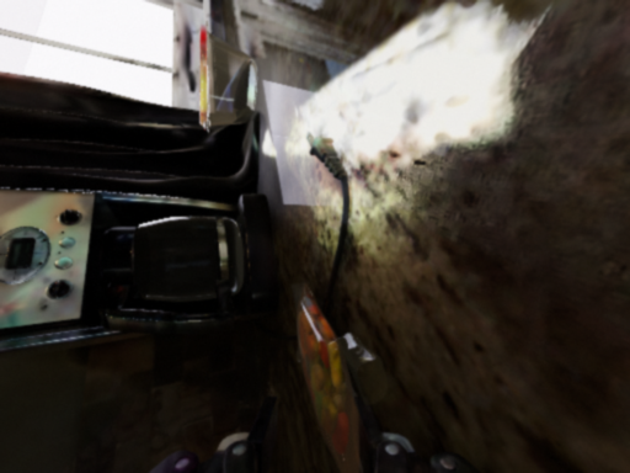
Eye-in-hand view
the power cable near <327, 155> depth (from camera) (cm) = 18.3
true distance the coffee equipment near <206, 270> to the power cable near <327, 155> (cm) = 24.9
the spot at <70, 444> to the spot at <62, 313> depth separation (cm) = 12.3
depth diff the spot at <254, 290> - the spot at <233, 458> (cm) = 25.4
distance from the spot at <254, 290> to the spot at <80, 400> (cm) = 37.1
the coffee equipment near <206, 270> distance from lens (cm) = 33.7
range to the spot at <156, 205> (cm) = 36.8
distance camera to the spot at <80, 400> (cm) = 40.4
